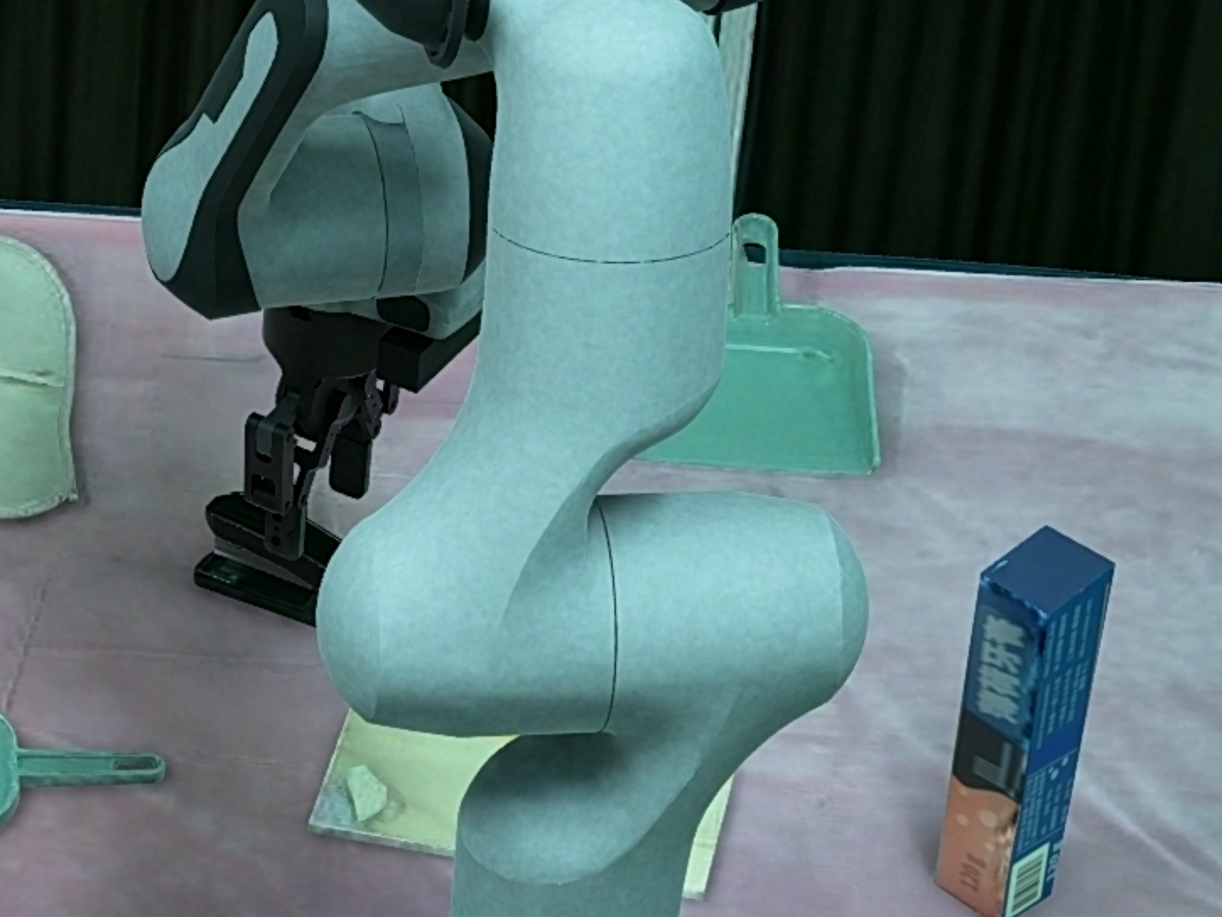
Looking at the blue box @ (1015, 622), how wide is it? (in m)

roughly 0.07 meters

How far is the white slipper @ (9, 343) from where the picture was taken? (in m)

roughly 3.53 meters

